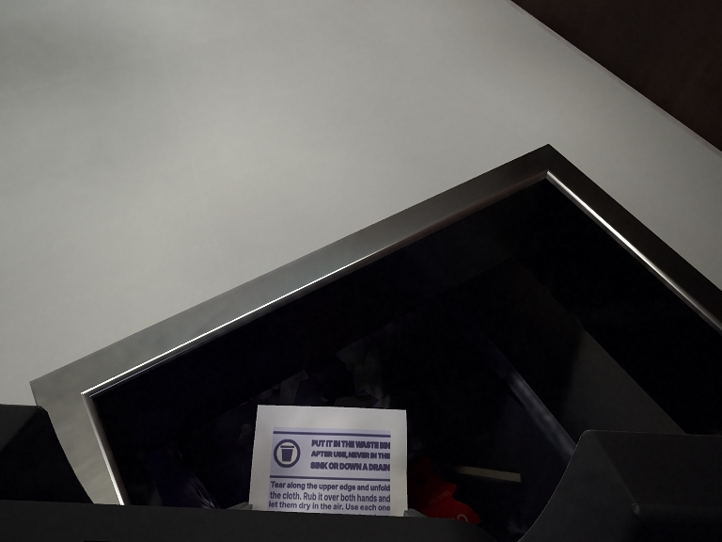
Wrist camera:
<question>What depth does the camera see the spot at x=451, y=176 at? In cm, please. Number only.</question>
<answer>30.6</answer>
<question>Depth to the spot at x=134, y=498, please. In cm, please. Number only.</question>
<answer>21.0</answer>
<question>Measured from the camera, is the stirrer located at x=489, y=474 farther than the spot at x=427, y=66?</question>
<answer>Yes.</answer>
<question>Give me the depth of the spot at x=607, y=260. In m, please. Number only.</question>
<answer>0.300</answer>
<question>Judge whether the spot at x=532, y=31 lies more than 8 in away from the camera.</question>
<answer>Yes.</answer>
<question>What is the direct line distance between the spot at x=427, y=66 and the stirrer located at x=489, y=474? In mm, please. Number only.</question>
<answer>329</answer>
